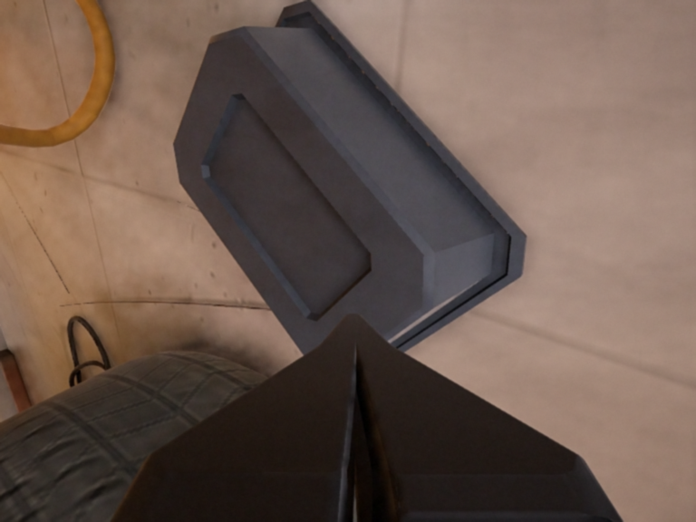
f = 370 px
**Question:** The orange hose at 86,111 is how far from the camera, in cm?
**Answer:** 32.1 cm

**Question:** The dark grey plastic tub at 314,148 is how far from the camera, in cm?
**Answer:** 15.2 cm

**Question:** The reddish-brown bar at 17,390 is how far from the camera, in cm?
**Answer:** 104.1 cm

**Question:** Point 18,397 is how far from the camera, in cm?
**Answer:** 104.7 cm

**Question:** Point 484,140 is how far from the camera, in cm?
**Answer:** 16.6 cm

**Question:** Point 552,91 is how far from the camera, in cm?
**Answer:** 14.6 cm

